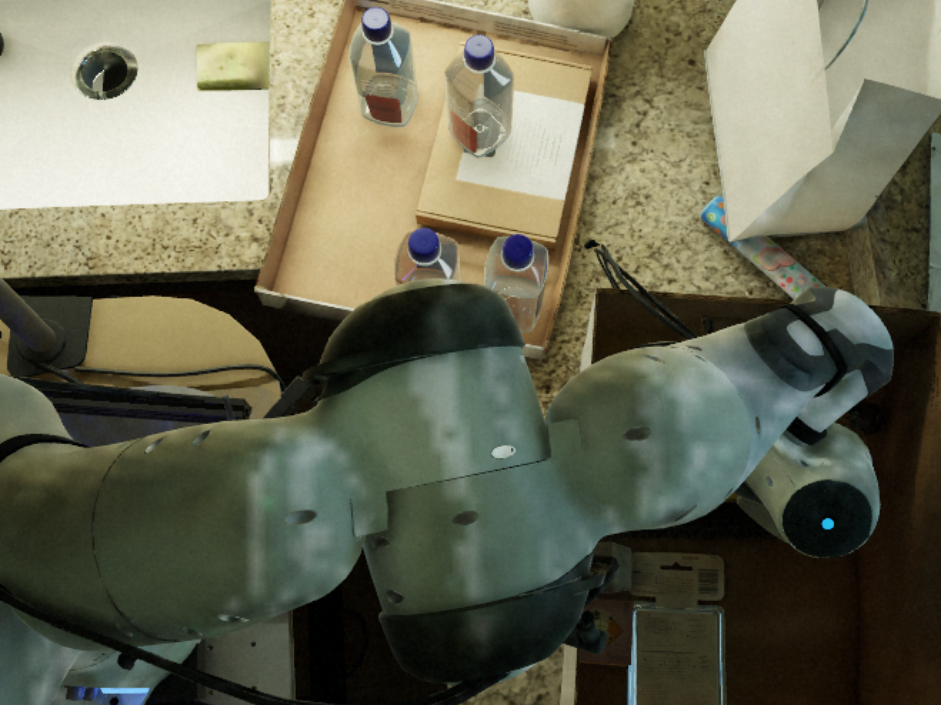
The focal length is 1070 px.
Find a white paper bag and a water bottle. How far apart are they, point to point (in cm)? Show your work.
White paper bag: pixel (833, 40), depth ≈ 115.7 cm
Water bottle: pixel (394, 73), depth ≈ 114.3 cm
Difference across the image ≈ 47.5 cm
Depth difference = 115.7 - 114.3 = 1.4 cm
Total distance = √(difference across the image² + depth difference²) = √(47.5² + 1.4²) = 47.5 cm
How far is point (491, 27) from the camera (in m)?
1.295
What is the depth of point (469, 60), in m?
1.072
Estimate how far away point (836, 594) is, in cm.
112.7
